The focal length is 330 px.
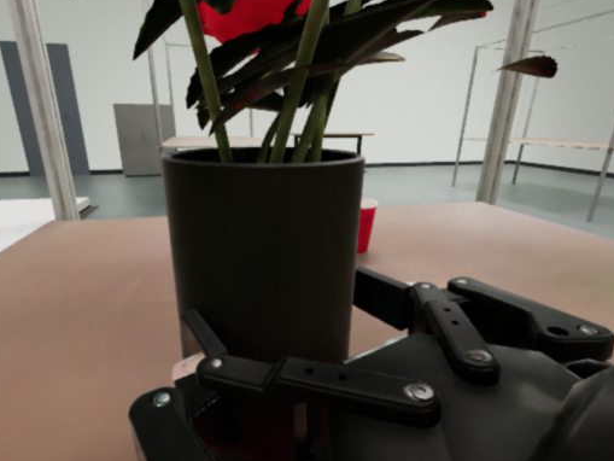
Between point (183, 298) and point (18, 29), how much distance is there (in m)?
0.828

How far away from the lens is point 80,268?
50.6 cm

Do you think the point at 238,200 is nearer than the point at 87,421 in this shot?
Yes

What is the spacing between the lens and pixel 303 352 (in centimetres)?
14.3

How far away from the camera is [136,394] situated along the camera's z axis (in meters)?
0.277

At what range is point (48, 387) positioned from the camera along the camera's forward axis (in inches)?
10.89

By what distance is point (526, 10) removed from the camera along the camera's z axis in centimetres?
91.3

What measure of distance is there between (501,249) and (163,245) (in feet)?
2.093

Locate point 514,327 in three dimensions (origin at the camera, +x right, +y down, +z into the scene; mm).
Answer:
(85, 40, 145)

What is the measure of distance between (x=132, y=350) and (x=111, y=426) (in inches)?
3.67

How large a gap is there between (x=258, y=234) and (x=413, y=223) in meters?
0.728

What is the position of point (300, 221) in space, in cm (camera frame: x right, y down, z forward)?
(-0.3, -0.3, 12.4)

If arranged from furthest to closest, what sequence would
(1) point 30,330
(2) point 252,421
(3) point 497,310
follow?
(1) point 30,330
(3) point 497,310
(2) point 252,421

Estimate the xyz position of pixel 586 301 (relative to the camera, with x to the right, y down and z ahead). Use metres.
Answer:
(0.372, 0.095, 0.476)

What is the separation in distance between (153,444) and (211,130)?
10.0 cm

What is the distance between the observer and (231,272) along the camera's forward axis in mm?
126

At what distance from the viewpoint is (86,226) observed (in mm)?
709

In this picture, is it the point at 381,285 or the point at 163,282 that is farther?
the point at 163,282

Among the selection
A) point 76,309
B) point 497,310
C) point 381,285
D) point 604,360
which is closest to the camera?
point 604,360

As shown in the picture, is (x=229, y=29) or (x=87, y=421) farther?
(x=87, y=421)

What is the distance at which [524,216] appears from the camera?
2.919 feet

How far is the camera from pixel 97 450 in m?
0.227
